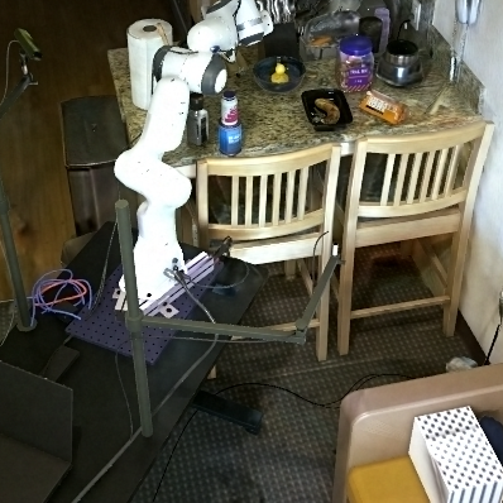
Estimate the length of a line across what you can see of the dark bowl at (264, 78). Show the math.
Physical size: about 18.3 cm
Edges: (254, 74), (304, 74)
Apparent size = 304 - 254 = 50 px
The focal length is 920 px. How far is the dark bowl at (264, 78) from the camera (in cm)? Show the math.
Distance = focal length * physical size / apparent size = 920 * 18.3 / 50 = 336.7 cm
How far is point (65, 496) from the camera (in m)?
2.270
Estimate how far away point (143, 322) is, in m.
2.143
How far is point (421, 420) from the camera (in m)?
2.570
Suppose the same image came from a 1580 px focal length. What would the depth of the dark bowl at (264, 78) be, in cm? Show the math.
Distance = focal length * physical size / apparent size = 1580 * 18.3 / 50 = 578.3 cm
